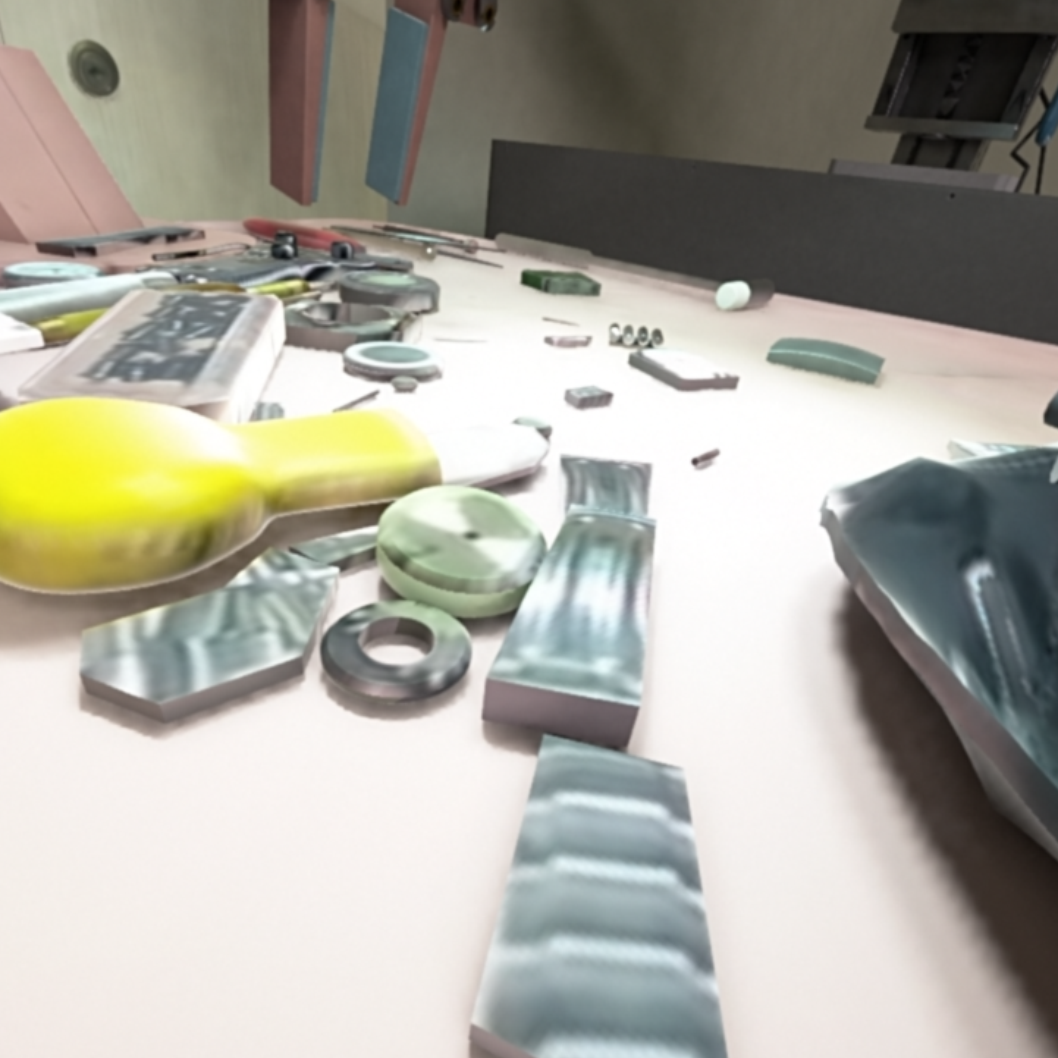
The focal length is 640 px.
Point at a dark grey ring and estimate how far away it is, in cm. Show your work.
Pixel: (335, 650)
Endpoints: (320, 652), (472, 652)
Size in pixels = 472 - 320 = 152 px
Real size ≈ 1.6 cm
Depth = focal length * real size / size in pixels = 640 * 1.6 / 152 = 6.7 cm
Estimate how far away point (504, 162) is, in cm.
55.8
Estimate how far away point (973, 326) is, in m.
0.415
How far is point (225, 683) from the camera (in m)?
0.061
